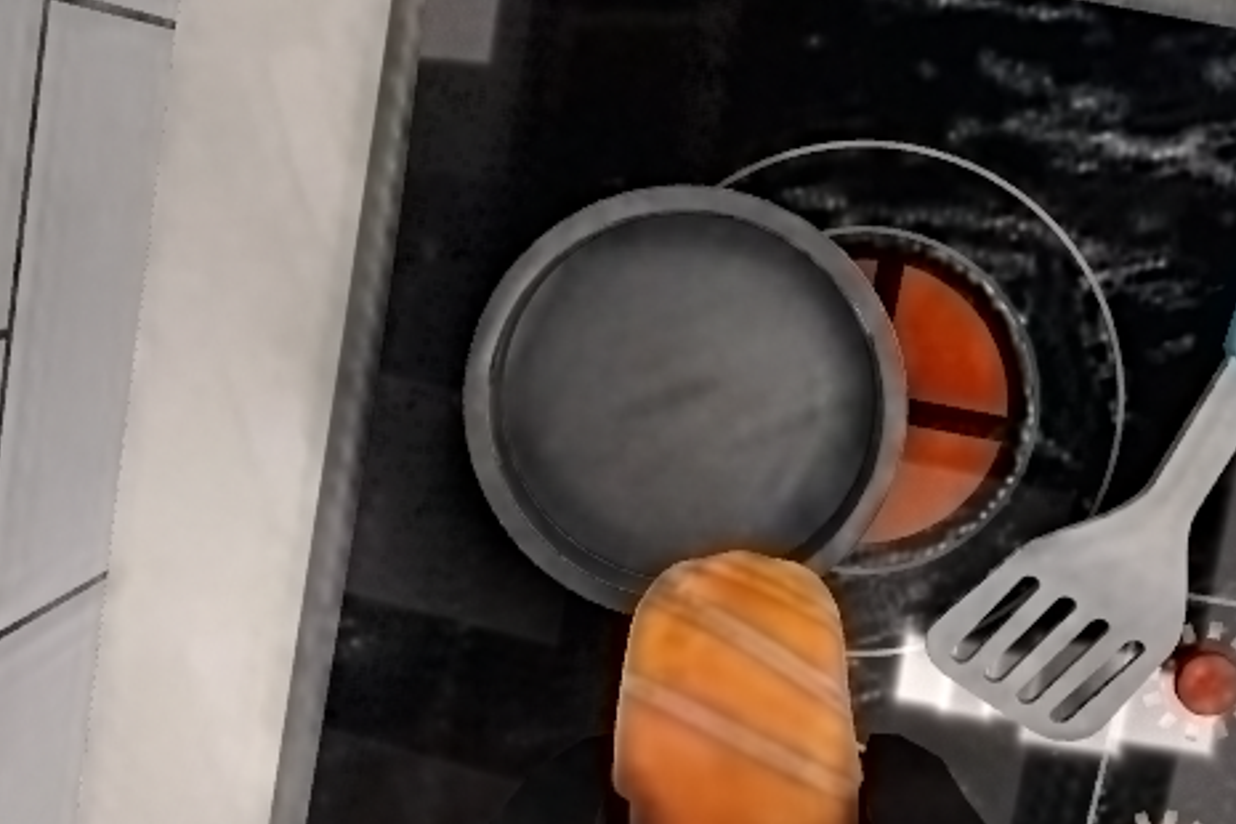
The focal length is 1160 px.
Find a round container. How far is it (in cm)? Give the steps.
Location: (660, 360)
Endpoints: (465, 436), (900, 349)
Size in the image = √((900 - 465)² + (436 - 349)²) = 444 px
Physical size ≈ 6.6 cm
Distance from the camera = focal length · physical size / size in the image = 1160 · 6.6 / 444 = 17.2 cm
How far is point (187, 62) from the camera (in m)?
0.200
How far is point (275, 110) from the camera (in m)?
0.201
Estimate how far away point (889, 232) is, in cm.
19.9
